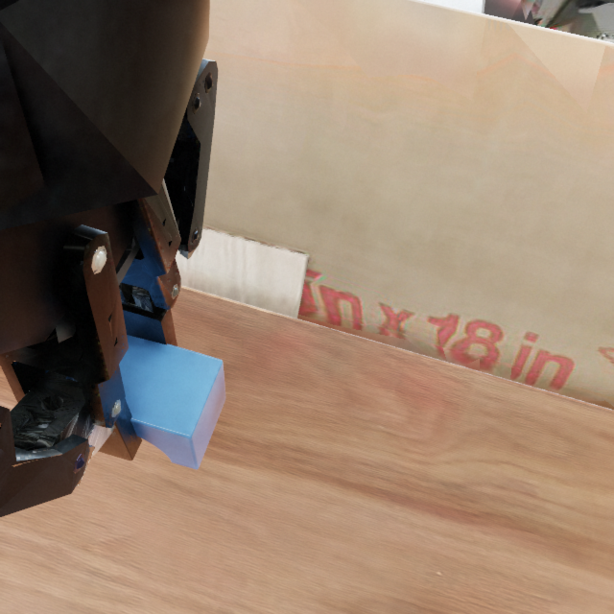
the blue arch block at column 172, row 389 observed depth = 19 cm
depth reading for the spot at column 402, row 300 = 33 cm
the spot at column 191, row 269 observed depth = 36 cm
farther of the spot at column 529, row 338 and the spot at column 35, row 247 = The spot at column 529, row 338
the spot at column 432, row 152 distance from viewpoint = 27 cm
deeper of the spot at column 265, row 147 and the spot at column 78, row 400 = The spot at column 265, row 147
spatial distance the blue arch block at column 172, row 389 to the spot at column 265, row 147 = 15 cm
